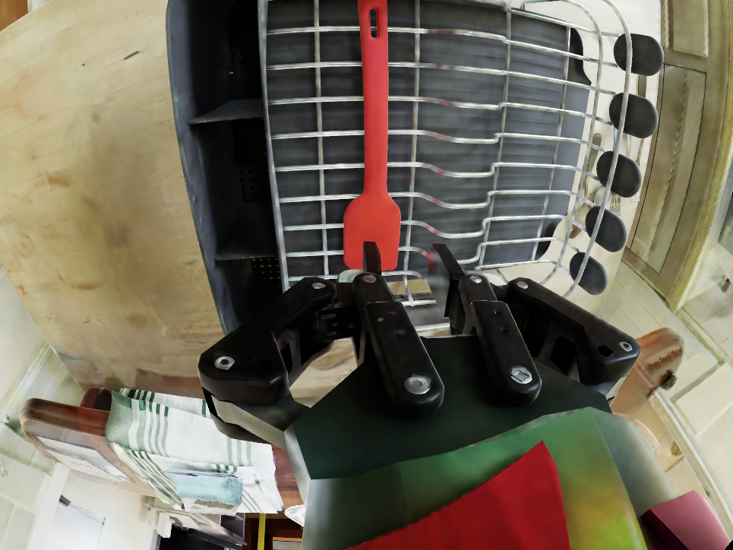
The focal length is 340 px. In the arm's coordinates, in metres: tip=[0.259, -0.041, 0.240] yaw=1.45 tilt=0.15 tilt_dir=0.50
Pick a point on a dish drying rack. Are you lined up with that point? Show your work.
Dish drying rack: pixel (620, 175)
Going straight down, the gripper lands at: (363, 165)
Gap right in the picture ≈ 0.247 m
Gap up in the picture ≈ 0.026 m (measured parallel to the ground, though from here the point appears below the landing spot)
Picture right, in the arm's axes = (cos(yaw), sin(yaw)) = (cos(1.45), sin(1.45)) = (0.121, 0.993)
Picture up, in the arm's axes = (-sin(yaw), cos(yaw)) = (-0.993, 0.121)
Move = gap right × picture right + gap up × picture up = 0.247 × (0.121, 0.993) + 0.026 × (-0.993, 0.121) = (0.004, 0.248) m
New position = tip + move = (0.259, -0.041) + (0.004, 0.248) = (0.263, 0.207) m
Length of the move = √(0.004² + 0.248²) = 0.248 m
Lined up (within 0.02 m)? 0.248 ≥ 0.02, so no
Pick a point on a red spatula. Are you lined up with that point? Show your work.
Red spatula: pixel (376, 226)
Going straight down, the gripper lands at: (363, 165)
Gap right in the picture ≈ 0.014 m
Gap up in the picture ≈ -0.058 m
Picture right, in the arm's axes = (cos(yaw), sin(yaw)) = (cos(1.45), sin(1.45)) = (0.121, 0.993)
Picture up, in the arm's axes = (-sin(yaw), cos(yaw)) = (-0.993, 0.121)
Move = gap right × picture right + gap up × picture up = 0.014 × (0.121, 0.993) + (-0.058) × (-0.993, 0.121) = (0.059, 0.007) m
New position = tip + move = (0.259, -0.041) + (0.059, 0.007) = (0.318, -0.034) m
Length of the move = √(0.059² + 0.007²) = 0.059 m
Lined up (within 0.02 m)? 0.059 ≥ 0.02, so no
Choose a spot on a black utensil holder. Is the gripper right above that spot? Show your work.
Black utensil holder: pixel (232, 112)
Going straight down, the gripper lands at: (363, 165)
Gap right in the picture ≈ -0.098 m
Gap up in the picture ≈ 0.061 m
Picture right, in the arm's axes = (cos(yaw), sin(yaw)) = (cos(1.45), sin(1.45)) = (0.121, 0.993)
Picture up, in the arm's axes = (-sin(yaw), cos(yaw)) = (-0.993, 0.121)
Move = gap right × picture right + gap up × picture up = -0.098 × (0.121, 0.993) + 0.061 × (-0.993, 0.121) = (-0.072, -0.090) m
New position = tip + move = (0.259, -0.041) + (-0.072, -0.090) = (0.187, -0.131) m
Length of the move = √((-0.072)² + (-0.090)²) = 0.115 m
Lined up (within 0.02 m)? 0.115 ≥ 0.02, so no
